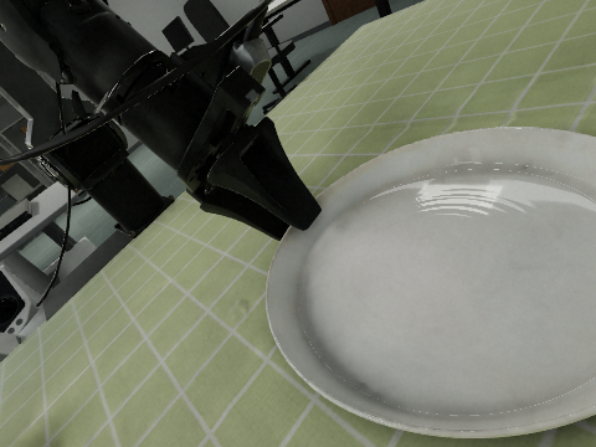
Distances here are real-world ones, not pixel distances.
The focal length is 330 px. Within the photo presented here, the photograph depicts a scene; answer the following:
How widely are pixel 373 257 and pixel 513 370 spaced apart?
8.9 centimetres

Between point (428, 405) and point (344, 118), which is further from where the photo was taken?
point (344, 118)

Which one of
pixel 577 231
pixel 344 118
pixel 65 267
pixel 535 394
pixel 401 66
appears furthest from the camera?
pixel 65 267

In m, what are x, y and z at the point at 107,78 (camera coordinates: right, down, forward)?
(-0.118, -0.090, 0.196)

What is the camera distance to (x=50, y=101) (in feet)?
1.201

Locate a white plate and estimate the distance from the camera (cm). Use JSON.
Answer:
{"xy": [564, 225], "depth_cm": 17.0}

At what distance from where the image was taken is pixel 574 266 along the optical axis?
154 mm

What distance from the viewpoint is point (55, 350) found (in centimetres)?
31.7

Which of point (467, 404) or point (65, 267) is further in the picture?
point (65, 267)

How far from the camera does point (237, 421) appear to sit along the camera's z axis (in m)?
0.172

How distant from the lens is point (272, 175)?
0.729 feet

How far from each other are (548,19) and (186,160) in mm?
349

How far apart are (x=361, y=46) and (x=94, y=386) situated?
0.586m

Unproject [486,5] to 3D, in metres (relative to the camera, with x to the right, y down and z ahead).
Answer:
(0.221, -0.260, 0.425)

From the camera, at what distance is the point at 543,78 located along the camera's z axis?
26.5 centimetres

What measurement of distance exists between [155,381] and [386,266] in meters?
0.171

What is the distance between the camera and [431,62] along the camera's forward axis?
38.2cm

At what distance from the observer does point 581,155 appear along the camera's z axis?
0.595 ft
